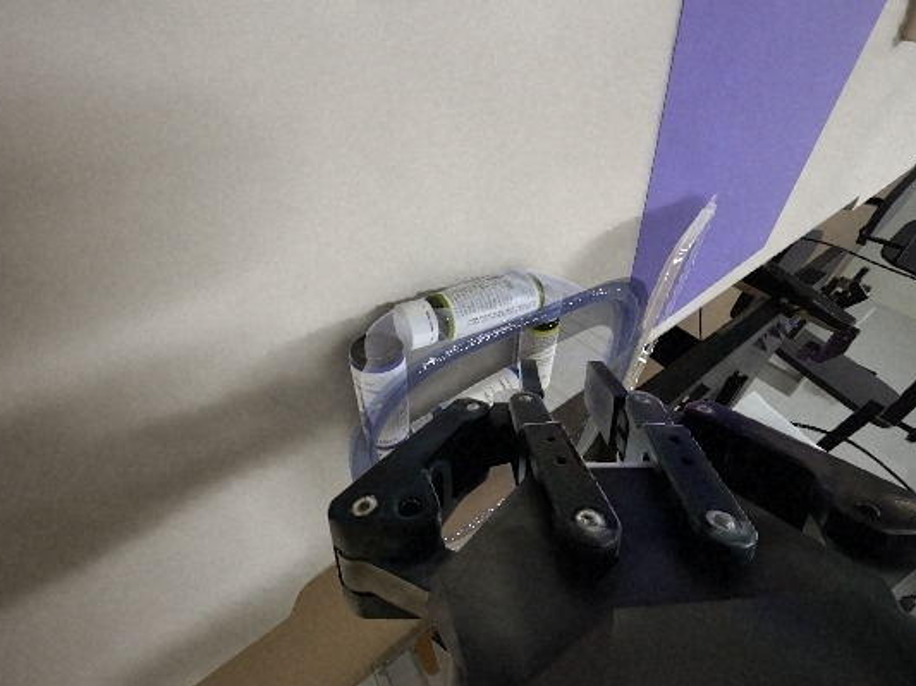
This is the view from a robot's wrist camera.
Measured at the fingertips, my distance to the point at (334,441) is 12.7 centimetres.
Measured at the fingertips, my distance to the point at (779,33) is 25.8 centimetres.
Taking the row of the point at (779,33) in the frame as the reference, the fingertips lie below it.
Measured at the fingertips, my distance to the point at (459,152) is 10.8 centimetres.
